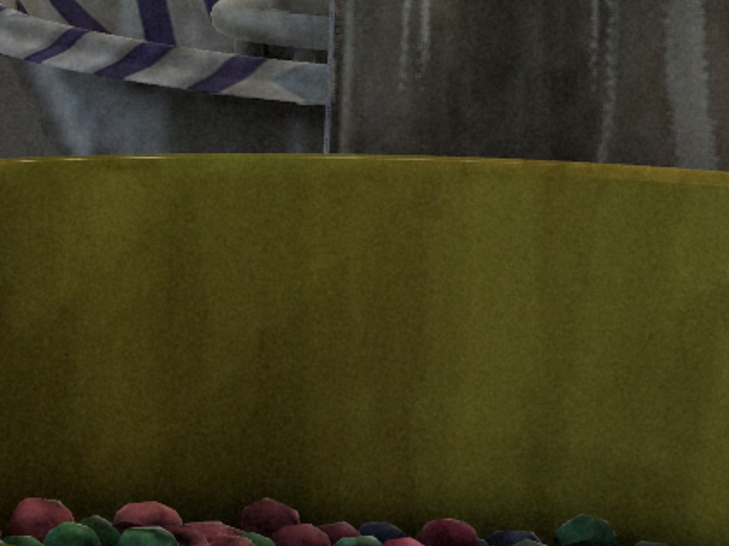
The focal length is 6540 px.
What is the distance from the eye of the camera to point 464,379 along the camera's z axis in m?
0.568

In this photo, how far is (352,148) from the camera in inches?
26.43

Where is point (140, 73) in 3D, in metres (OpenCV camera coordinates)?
(-0.028, -0.025, 0.830)

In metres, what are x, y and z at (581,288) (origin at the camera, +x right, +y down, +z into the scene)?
(0.019, 0.001, 0.570)

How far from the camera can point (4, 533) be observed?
55.1cm

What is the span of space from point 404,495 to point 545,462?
0.013m

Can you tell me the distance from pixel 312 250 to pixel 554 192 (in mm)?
22

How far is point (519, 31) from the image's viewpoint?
26.25 inches

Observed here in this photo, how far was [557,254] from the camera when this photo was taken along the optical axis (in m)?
0.571

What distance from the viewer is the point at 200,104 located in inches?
32.95

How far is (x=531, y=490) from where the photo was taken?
1.856 ft

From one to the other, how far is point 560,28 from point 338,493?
0.380 ft

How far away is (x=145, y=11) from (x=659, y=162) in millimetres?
275

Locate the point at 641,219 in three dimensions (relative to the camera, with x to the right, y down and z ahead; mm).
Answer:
(24, -5, 571)

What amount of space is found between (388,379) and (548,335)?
15mm

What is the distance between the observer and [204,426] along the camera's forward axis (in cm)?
56.2

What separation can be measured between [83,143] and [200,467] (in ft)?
0.993

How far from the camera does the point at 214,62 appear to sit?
828 millimetres
